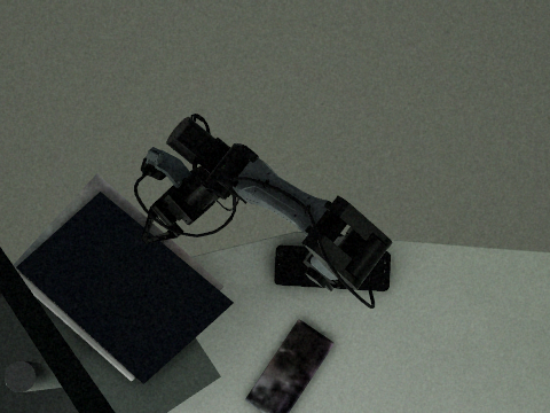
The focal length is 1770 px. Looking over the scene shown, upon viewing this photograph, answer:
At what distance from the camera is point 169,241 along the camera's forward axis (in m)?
2.944

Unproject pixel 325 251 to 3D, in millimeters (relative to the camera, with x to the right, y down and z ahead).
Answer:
(76, 67, 2636)

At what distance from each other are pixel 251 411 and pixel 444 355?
34.9 centimetres

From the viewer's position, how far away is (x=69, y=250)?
9.548 ft

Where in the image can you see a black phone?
(284, 380)

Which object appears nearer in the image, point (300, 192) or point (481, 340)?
point (300, 192)

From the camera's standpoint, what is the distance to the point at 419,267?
3094 mm

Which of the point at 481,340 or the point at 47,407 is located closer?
the point at 481,340

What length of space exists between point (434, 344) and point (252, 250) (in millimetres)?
357

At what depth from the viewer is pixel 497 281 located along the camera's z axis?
3.101 metres

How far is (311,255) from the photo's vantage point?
9.570ft

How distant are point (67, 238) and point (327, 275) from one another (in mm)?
432

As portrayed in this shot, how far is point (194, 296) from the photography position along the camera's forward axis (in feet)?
9.610

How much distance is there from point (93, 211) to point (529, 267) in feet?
2.543

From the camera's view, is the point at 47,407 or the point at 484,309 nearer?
the point at 484,309

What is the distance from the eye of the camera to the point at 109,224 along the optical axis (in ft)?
9.600

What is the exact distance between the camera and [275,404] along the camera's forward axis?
9.987ft

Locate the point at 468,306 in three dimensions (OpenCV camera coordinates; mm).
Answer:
(337, 175, 3093)
